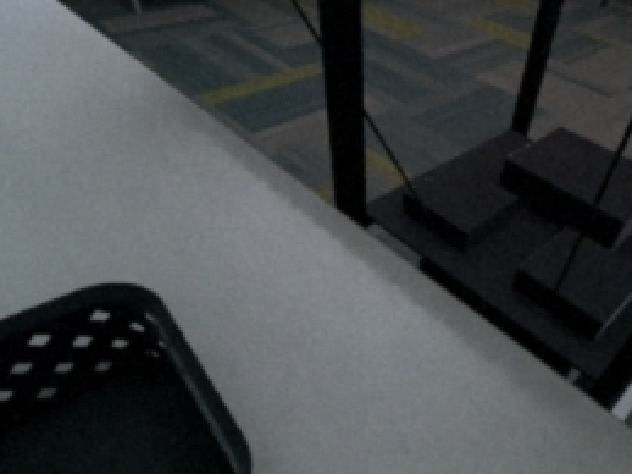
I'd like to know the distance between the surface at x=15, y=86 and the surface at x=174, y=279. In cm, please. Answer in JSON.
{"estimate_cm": 34.0}
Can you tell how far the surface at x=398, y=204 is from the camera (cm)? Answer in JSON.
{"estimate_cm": 65.9}
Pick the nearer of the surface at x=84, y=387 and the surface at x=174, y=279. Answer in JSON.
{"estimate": "surface at x=84, y=387"}
